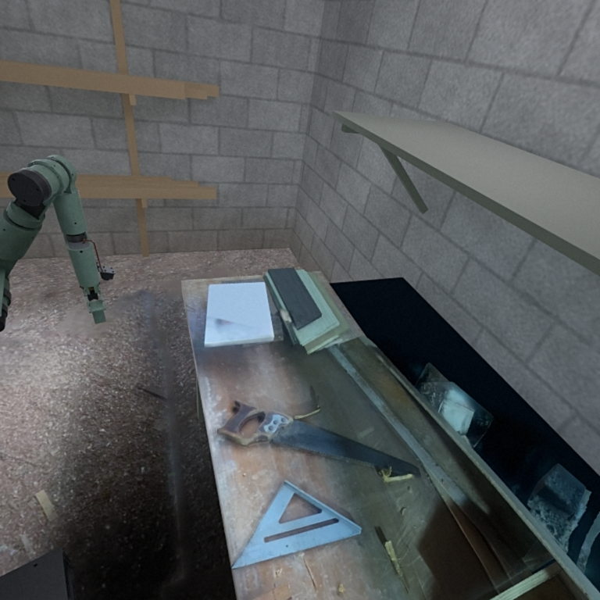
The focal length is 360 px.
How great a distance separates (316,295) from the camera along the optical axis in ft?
4.36

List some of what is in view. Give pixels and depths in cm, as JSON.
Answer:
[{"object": "grey speed square", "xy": [267, 529], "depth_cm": 70.5}, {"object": "white board", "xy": [230, 303], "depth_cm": 112.7}, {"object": "hand saw", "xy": [285, 424], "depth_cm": 89.3}, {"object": "grey batten", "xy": [416, 450], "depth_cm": 88.4}]

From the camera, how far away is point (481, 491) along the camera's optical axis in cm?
79.5

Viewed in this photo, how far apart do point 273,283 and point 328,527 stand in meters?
0.83

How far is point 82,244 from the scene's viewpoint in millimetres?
727

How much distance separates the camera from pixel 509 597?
0.62 meters

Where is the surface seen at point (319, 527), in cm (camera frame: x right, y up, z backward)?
(4.0, -45.6, -71.9)

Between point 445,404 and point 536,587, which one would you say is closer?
point 536,587

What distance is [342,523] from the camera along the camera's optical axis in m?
0.73

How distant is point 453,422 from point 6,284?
111.7 centimetres

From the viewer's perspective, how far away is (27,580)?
0.92 m

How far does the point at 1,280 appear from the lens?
730 millimetres

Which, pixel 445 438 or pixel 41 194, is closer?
pixel 41 194

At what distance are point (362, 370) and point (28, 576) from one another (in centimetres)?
102.8

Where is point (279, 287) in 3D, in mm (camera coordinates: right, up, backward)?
(-76, 44, -1312)

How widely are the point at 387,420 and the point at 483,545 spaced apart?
316 millimetres

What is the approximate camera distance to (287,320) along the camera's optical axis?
1.23 m

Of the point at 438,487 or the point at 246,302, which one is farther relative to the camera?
the point at 246,302
